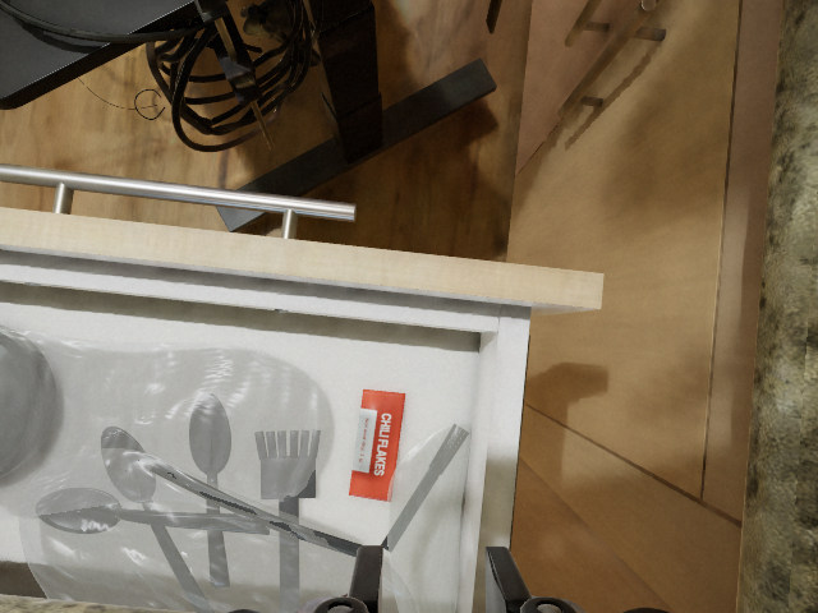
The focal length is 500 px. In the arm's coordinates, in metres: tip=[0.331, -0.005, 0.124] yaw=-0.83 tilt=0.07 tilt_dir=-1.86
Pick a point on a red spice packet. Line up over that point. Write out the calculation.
Red spice packet: at (375, 413)
Going straight down, the gripper lands at: (411, 443)
Offset right in the image ≈ -0.024 m
Offset up in the image ≈ 0.020 m
Image right, in the arm's axes = (cos(yaw), sin(yaw)) = (cos(-0.83), sin(-0.83)) = (0.675, -0.738)
Image up, in the arm's axes = (-sin(yaw), cos(yaw)) = (0.738, 0.675)
Move = offset right · image right + offset up · image up = -0.024 · (0.675, -0.738) + 0.020 · (0.738, 0.675) = (-0.001, 0.031) m
New position = tip + move = (0.331, -0.005) + (-0.001, 0.031) = (0.330, 0.026) m
Length of the move = √((-0.001)² + 0.031²) = 0.031 m
Lined up before the move (within 0.02 m)? 0.031 ≥ 0.02, so no
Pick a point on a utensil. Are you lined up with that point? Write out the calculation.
Utensil: at (441, 468)
Going straight down, the gripper lands at: (411, 443)
Offset right in the image ≈ 0.018 m
Offset up in the image ≈ -0.014 m
Image right, in the arm's axes = (cos(yaw), sin(yaw)) = (cos(-0.83), sin(-0.83)) = (0.675, -0.738)
Image up, in the arm's axes = (-sin(yaw), cos(yaw)) = (0.738, 0.675)
Move = offset right · image right + offset up · image up = 0.018 · (0.675, -0.738) + (-0.014) · (0.738, 0.675) = (0.002, -0.023) m
New position = tip + move = (0.331, -0.005) + (0.002, -0.023) = (0.333, -0.028) m
Length of the move = √(0.002² + (-0.023)²) = 0.023 m
Lined up (within 0.02 m)? 0.023 ≥ 0.02, so no
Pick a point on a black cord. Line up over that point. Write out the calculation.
Black cord: at (108, 36)
Going straight down, the gripper lands at: (411, 443)
Offset right in the image ≈ -0.190 m
Offset up in the image ≈ 0.254 m
Image right, in the arm's axes = (cos(yaw), sin(yaw)) = (cos(-0.83), sin(-0.83)) = (0.675, -0.738)
Image up, in the arm's axes = (-sin(yaw), cos(yaw)) = (0.738, 0.675)
Move = offset right · image right + offset up · image up = -0.190 · (0.675, -0.738) + 0.254 · (0.738, 0.675) = (0.059, 0.312) m
New position = tip + move = (0.331, -0.005) + (0.059, 0.312) = (0.390, 0.307) m
Length of the move = √(0.059² + 0.312²) = 0.318 m
Lined up before the move (within 0.02 m)? 0.318 ≥ 0.02, so no
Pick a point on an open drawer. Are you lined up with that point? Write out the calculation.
Open drawer: at (226, 280)
Going straight down, the gripper lands at: (411, 443)
Offset right in the image ≈ -0.104 m
Offset up in the image ≈ 0.100 m
Image right, in the arm's axes = (cos(yaw), sin(yaw)) = (cos(-0.83), sin(-0.83)) = (0.675, -0.738)
Image up, in the arm's axes = (-sin(yaw), cos(yaw)) = (0.738, 0.675)
Move = offset right · image right + offset up · image up = -0.104 · (0.675, -0.738) + 0.100 · (0.738, 0.675) = (0.004, 0.144) m
New position = tip + move = (0.331, -0.005) + (0.004, 0.144) = (0.335, 0.139) m
Length of the move = √(0.004² + 0.144²) = 0.144 m
Lined up (within 0.02 m)? 0.144 ≥ 0.02, so no
